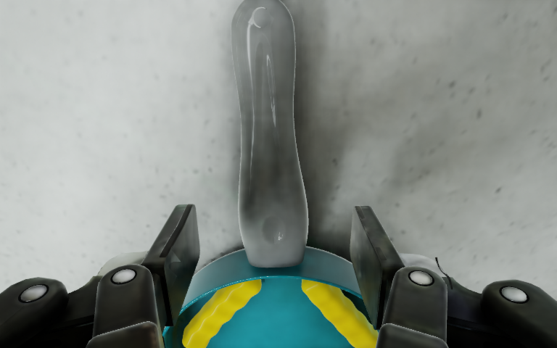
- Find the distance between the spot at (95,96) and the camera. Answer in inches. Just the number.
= 5.4
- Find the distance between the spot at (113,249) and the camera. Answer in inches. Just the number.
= 6.5
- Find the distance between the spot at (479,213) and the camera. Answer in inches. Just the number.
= 6.2
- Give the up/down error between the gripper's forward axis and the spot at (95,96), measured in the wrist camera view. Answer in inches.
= 1.7 up
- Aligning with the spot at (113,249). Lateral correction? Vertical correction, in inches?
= 2.9 left; 1.1 down
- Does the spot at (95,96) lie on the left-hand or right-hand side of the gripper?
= left
